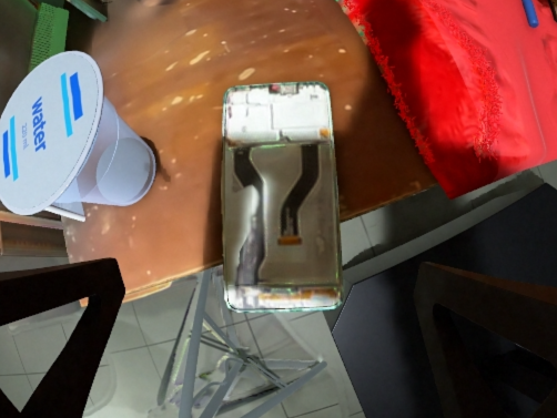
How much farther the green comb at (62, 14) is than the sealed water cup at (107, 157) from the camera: 9 cm.
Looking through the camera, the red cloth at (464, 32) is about 16 cm away.
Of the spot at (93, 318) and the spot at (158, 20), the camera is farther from the spot at (158, 20).
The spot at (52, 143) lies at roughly 10 cm from the camera.
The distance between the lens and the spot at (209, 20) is 21 cm.
